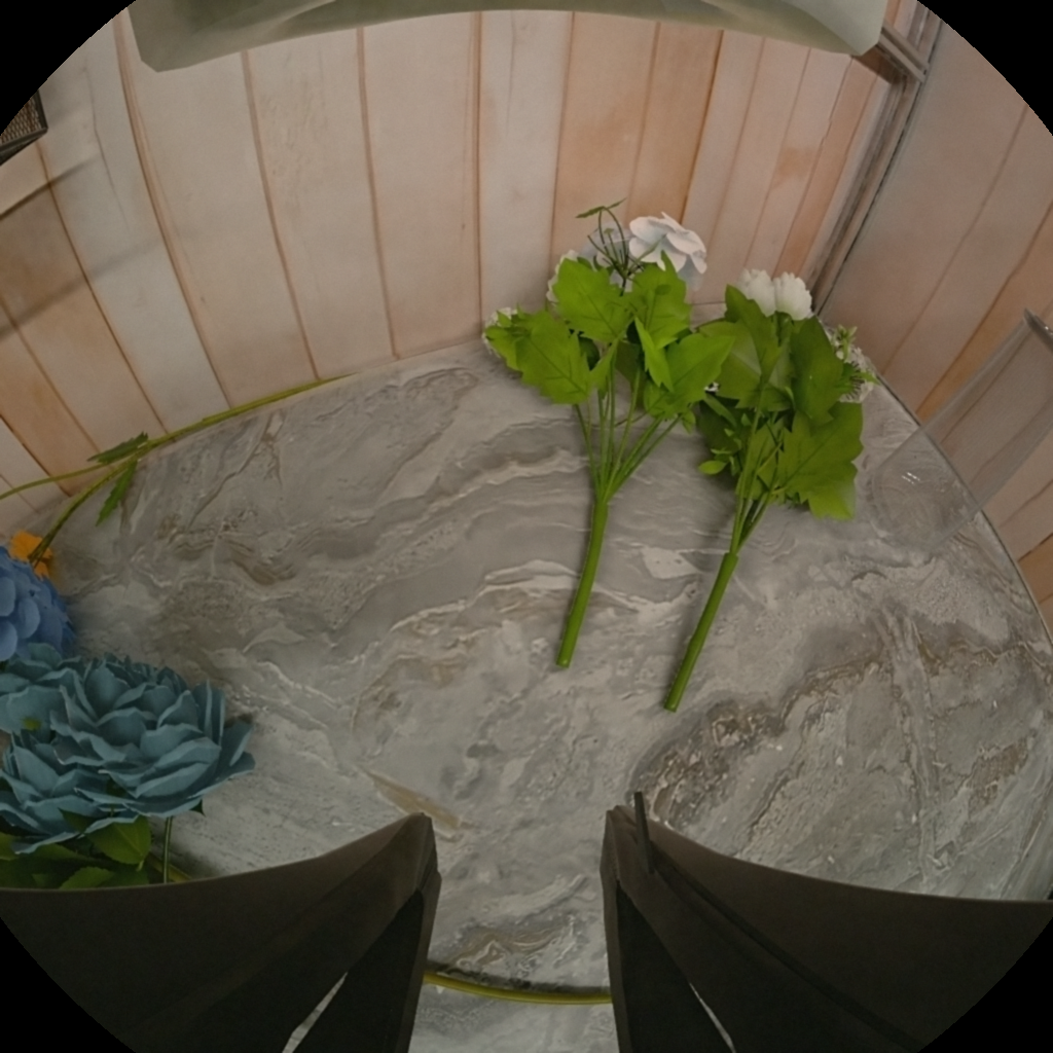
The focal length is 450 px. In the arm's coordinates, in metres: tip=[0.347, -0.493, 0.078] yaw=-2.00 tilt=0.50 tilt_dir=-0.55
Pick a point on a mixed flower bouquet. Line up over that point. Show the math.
Mixed flower bouquet: pixel (796, 365)
Going straight down, the gripper lands at: (503, 796)
Offset right in the image ≈ 0.174 m
Offset up in the image ≈ 0.220 m
Image right, in the arm's axes = (cos(yaw), sin(yaw)) = (cos(-2.00), sin(-2.00)) = (-0.416, -0.909)
Image up, in the arm's axes = (-sin(yaw), cos(yaw)) = (0.909, -0.416)
Move = offset right · image right + offset up · image up = 0.174 · (-0.416, -0.909) + 0.220 · (0.909, -0.416) = (0.128, -0.250) m
Target = tip + move = (0.347, -0.493) + (0.128, -0.250) = (0.475, -0.743) m
Distance to move = √(0.128² + (-0.250)²) = 0.281 m
Lined up before moving (within 0.02 m)? 0.281 ≥ 0.02, so no
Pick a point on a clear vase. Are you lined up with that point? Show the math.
Clear vase: pixel (1017, 407)
Going straight down, the gripper lands at: (503, 796)
Offset right in the image ≈ 0.304 m
Offset up in the image ≈ 0.155 m
Image right, in the arm's axes = (cos(yaw), sin(yaw)) = (cos(-2.00), sin(-2.00)) = (-0.416, -0.909)
Image up, in the arm's axes = (-sin(yaw), cos(yaw)) = (0.909, -0.416)
Move = offset right · image right + offset up · image up = 0.304 · (-0.416, -0.909) + 0.155 · (0.909, -0.416) = (0.014, -0.341) m
Target = tip + move = (0.347, -0.493) + (0.014, -0.341) = (0.361, -0.834) m
Distance to move = √(0.014² + (-0.341)²) = 0.341 m
Lined up (within 0.02 m)? 0.341 ≥ 0.02, so no
